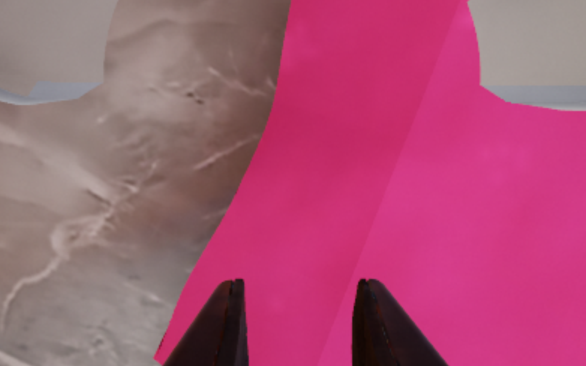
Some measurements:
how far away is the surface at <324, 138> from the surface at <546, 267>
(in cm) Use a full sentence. Measured in 3D, the distance from the surface at <546, 267> to the surface at <324, 138> is 6.9cm.
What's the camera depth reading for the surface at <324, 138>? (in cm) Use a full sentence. From the viewpoint of this photo, the surface at <324, 138> is 19.4cm away.
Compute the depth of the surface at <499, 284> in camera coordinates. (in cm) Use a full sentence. From where the picture was taken, the surface at <499, 284> is about 17.9cm away.
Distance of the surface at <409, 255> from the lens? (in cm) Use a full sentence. The surface at <409, 255> sits 18.1cm from the camera.
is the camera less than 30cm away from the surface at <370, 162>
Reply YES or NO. YES.
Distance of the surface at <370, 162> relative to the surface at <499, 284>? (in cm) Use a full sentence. The estimated distance from the surface at <370, 162> to the surface at <499, 284> is 4.7cm.
